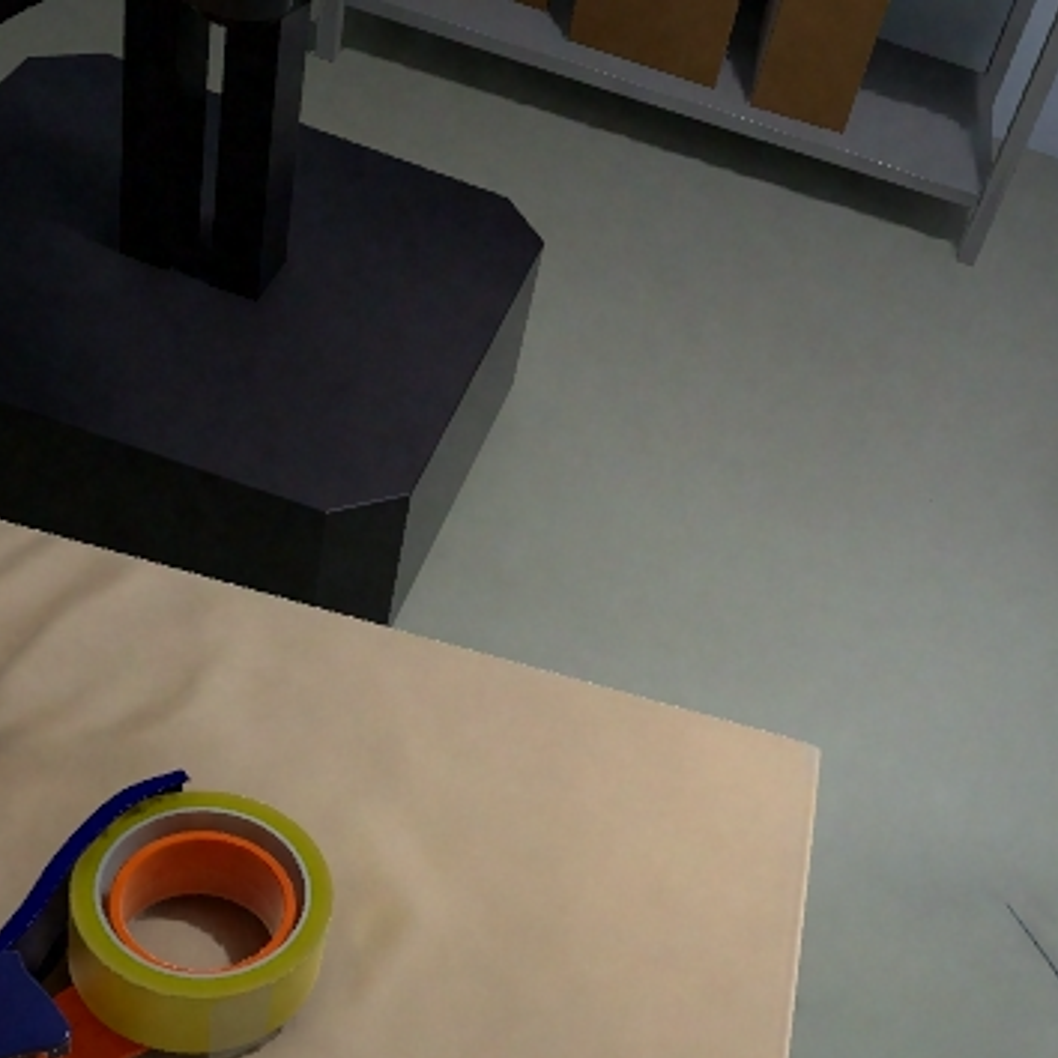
the yellow tape roll @ 124,987 width across: 3.7 in.
depth to the yellow tape roll @ 124,987: 25.7 in.
